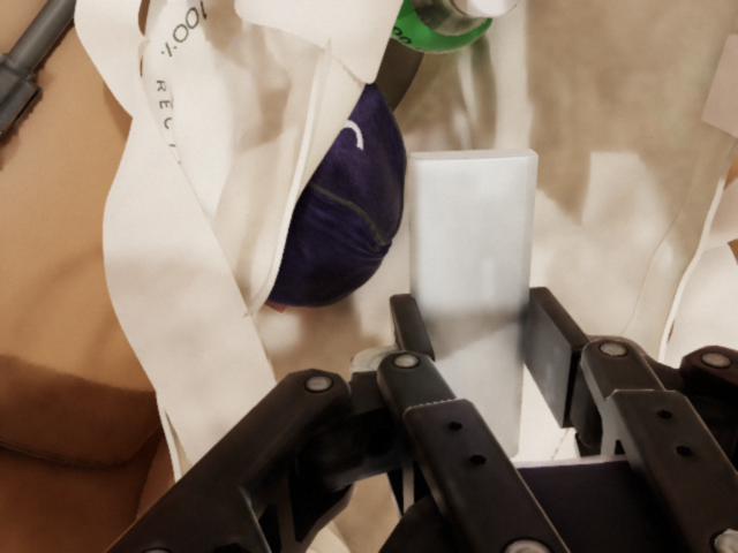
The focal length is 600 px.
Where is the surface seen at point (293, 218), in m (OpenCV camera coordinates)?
(-0.041, -0.032, 0.327)

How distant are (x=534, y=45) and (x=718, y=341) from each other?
6.47 inches

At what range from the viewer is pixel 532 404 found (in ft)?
0.909

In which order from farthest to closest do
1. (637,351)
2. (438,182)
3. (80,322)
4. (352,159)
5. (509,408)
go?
(80,322)
(352,159)
(509,408)
(438,182)
(637,351)

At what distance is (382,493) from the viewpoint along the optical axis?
12.61 inches

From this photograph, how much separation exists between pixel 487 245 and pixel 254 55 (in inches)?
7.50

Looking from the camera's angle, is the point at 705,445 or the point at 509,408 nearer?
the point at 705,445

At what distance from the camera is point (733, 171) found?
293mm

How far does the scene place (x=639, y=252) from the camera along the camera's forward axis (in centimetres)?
23.2

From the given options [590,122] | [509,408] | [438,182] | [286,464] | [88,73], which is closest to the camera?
[286,464]

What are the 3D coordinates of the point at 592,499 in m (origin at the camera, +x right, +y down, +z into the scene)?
(0.033, 0.033, 0.088)

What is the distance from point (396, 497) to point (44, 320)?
0.432 m

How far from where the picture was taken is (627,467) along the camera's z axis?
0.314ft

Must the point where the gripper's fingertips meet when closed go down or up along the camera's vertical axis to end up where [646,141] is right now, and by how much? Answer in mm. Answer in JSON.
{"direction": "up", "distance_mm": 66}

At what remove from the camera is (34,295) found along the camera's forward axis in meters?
0.452

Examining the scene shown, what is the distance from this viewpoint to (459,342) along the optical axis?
16.3cm

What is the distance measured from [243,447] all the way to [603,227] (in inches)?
8.16

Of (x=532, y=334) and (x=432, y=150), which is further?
(x=432, y=150)

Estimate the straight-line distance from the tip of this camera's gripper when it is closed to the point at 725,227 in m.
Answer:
0.114

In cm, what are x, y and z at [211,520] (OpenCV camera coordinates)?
(-2.2, 3.4, 8.3)

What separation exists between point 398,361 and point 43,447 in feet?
1.778

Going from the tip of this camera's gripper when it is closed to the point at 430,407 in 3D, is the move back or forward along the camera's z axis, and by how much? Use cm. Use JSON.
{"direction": "back", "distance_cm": 7.2}

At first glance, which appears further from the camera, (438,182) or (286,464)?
(438,182)

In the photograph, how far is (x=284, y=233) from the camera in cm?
15.3

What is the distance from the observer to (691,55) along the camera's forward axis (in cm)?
20.6

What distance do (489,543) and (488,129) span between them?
0.980 ft

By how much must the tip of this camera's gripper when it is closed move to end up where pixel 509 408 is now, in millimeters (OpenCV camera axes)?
(13, 24, 1)
